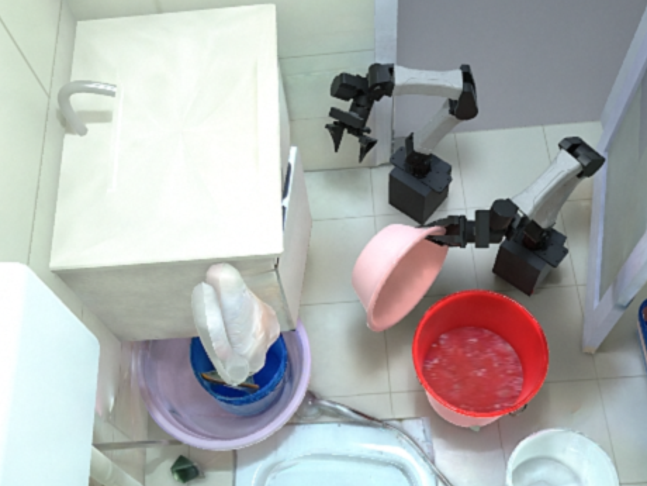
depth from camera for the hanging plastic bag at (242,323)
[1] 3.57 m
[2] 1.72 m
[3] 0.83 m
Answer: [2] 1.72 m
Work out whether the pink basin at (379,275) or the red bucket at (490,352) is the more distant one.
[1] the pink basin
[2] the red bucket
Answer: [2] the red bucket
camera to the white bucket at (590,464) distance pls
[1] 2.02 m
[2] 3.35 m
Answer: [1] 2.02 m
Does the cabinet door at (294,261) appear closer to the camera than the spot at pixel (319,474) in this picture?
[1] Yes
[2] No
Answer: [1] Yes
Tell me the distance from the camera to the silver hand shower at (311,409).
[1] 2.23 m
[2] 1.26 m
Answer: [1] 2.23 m
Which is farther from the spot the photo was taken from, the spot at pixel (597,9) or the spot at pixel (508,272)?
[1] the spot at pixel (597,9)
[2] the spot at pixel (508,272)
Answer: [1] the spot at pixel (597,9)
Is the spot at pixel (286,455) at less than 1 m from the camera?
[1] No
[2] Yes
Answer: [1] No
